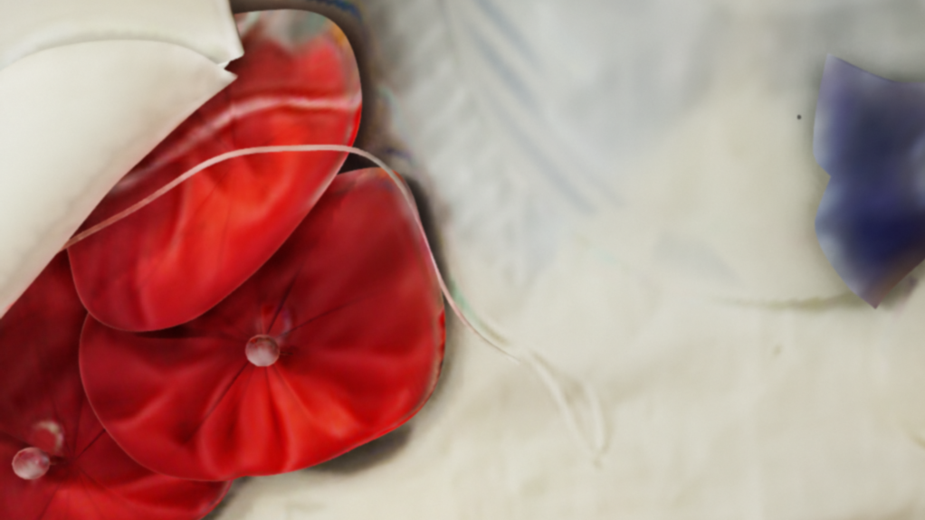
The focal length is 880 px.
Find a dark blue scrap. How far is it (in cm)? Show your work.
Pixel: (903, 164)
Edges: (862, 299), (910, 82)
Size in pixels = √((910 - 862)² + (299 - 82)²) = 222 px
Physical size ≈ 4.2 cm
Depth = focal length · physical size / size in pixels = 880 · 4.2 / 222 = 16.6 cm
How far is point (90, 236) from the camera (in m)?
0.165
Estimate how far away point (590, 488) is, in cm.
18.7
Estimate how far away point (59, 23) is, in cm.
14.7
